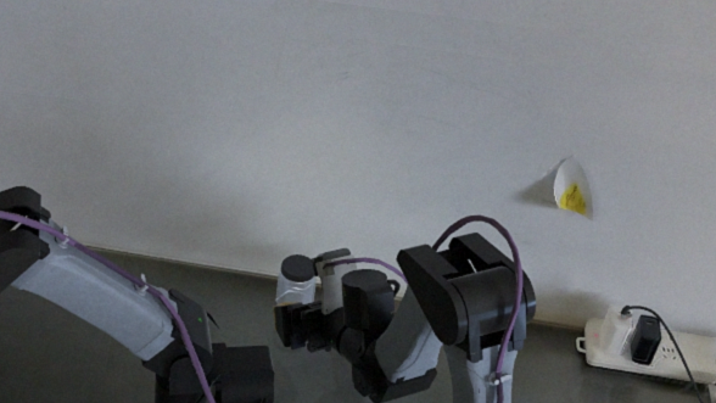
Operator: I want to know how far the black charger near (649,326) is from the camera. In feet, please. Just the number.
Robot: 5.0
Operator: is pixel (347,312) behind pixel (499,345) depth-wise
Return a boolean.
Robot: true
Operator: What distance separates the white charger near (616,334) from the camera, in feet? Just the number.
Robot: 5.0
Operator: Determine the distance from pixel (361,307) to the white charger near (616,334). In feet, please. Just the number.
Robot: 1.4
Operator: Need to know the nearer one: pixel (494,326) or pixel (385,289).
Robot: pixel (494,326)
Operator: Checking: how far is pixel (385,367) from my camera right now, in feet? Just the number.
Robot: 4.1
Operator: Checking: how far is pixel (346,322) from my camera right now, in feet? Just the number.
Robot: 4.4
